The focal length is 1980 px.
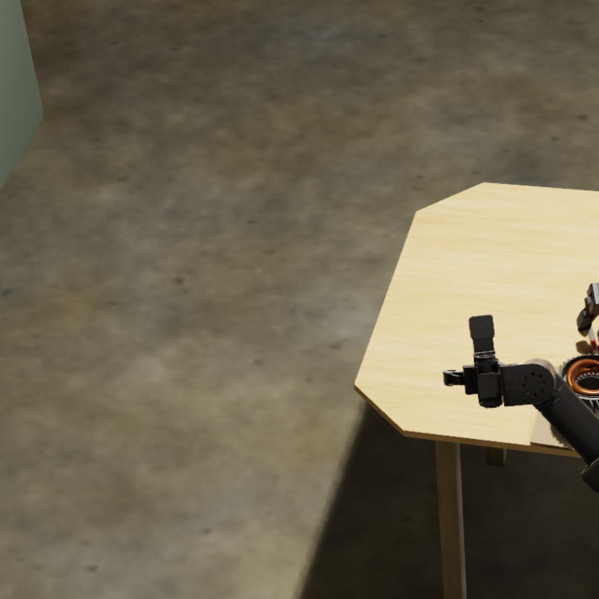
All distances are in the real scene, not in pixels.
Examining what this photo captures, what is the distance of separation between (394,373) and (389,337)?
0.124 meters

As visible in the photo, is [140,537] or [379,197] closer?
[140,537]

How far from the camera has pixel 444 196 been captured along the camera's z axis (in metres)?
6.173

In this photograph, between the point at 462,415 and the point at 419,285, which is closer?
the point at 462,415

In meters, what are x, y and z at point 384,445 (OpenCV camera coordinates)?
(0.228, 0.392, 5.314)

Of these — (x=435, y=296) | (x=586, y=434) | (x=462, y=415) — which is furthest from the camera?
(x=435, y=296)

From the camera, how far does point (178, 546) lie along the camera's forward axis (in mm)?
5078

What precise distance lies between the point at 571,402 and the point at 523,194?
3.920 feet

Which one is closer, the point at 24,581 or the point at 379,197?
the point at 24,581

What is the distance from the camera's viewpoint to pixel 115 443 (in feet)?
17.715

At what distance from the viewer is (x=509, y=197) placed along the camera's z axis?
4.846 m

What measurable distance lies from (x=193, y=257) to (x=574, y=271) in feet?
5.650

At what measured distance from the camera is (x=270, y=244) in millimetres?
6046

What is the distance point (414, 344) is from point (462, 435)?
12.55 inches

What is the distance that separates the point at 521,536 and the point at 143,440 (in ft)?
3.542

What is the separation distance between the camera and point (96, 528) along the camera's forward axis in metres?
5.150

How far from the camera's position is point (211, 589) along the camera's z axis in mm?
4952

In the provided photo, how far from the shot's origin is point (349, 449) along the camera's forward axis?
5.314m

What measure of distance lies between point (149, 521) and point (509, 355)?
1.232 meters

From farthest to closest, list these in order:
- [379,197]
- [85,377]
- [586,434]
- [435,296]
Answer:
[379,197], [85,377], [435,296], [586,434]

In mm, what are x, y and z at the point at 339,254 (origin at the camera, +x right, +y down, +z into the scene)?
(121, -136, 5983)

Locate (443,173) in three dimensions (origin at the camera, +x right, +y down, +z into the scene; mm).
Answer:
(455, -398, 6269)

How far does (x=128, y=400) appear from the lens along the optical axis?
18.160ft
